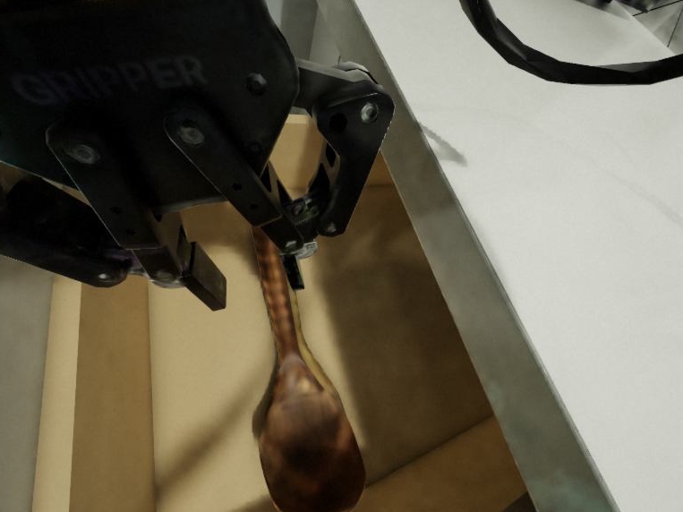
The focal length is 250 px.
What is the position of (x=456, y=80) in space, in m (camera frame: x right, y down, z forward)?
(0.068, -0.104, 0.148)

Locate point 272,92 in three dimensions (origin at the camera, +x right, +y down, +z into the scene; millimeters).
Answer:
(-18, -43, 65)

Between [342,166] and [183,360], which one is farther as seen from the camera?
[183,360]

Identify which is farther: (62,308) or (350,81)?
(62,308)

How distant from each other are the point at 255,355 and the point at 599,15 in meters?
0.648

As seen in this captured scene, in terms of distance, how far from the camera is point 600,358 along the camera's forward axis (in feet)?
0.303

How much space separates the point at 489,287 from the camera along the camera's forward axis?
0.320ft

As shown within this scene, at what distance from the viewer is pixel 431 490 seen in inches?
7.74

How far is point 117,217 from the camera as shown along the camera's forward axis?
0.074 meters

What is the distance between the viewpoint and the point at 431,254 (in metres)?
0.123

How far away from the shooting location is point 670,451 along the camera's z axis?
85 millimetres

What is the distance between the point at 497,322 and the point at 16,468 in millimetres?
201

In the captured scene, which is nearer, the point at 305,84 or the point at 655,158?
the point at 305,84

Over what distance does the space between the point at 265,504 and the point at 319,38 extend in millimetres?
461

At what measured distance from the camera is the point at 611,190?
0.492 feet

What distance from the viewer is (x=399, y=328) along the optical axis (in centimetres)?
29.7

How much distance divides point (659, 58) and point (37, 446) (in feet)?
2.454
